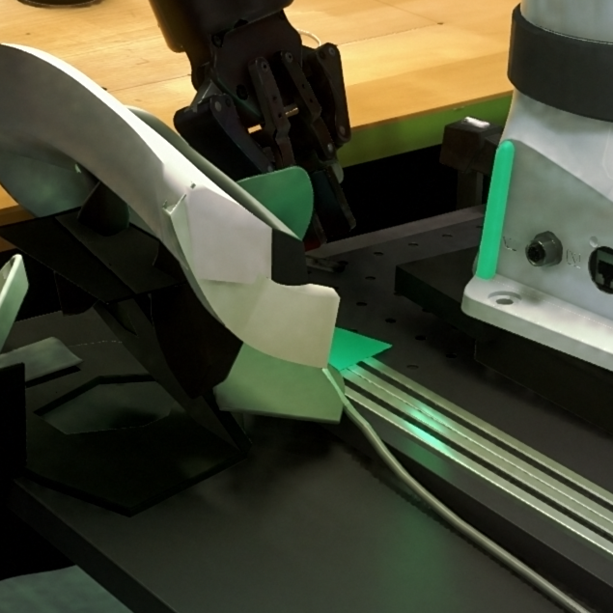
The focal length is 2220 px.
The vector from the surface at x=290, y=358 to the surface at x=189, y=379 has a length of 1.8 in.
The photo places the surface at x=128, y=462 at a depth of 41.2 in.
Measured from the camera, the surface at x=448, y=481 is 40.1 in away.
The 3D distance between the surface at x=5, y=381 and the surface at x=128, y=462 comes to 2.9 in.
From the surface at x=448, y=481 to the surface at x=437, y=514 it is 0.6 in.
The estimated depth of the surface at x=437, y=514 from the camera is 40.2 in.
